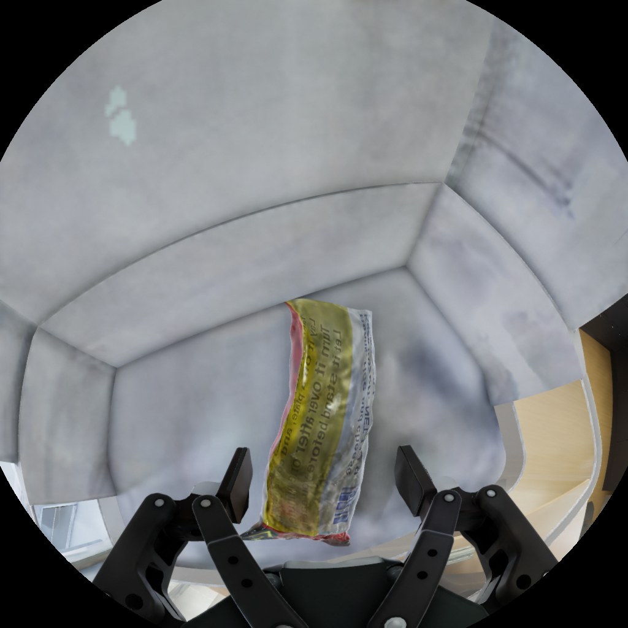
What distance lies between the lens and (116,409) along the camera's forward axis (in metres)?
0.15

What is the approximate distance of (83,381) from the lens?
0.407 feet

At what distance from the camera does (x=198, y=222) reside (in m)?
0.10

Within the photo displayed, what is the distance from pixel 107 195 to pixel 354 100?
11.3cm

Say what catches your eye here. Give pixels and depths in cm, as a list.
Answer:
- snack pack (313,425): 12.2 cm

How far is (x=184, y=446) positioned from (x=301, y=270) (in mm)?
157

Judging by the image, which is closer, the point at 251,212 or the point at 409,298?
the point at 251,212

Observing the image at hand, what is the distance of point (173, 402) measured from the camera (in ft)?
0.51

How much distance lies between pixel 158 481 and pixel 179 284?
0.15 metres

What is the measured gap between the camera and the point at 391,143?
0.10 meters

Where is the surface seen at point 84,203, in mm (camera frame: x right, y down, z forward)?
(-99, -47, 61)

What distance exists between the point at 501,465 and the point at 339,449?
0.490 feet

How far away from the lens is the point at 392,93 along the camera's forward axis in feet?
0.24

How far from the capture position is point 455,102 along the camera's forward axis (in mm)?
76

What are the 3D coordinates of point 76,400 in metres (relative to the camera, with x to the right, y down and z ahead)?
(-0.183, 0.067, 0.112)

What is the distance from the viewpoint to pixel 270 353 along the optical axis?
0.17 meters

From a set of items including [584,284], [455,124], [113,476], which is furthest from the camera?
[113,476]

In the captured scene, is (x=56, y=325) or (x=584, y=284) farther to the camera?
(x=56, y=325)
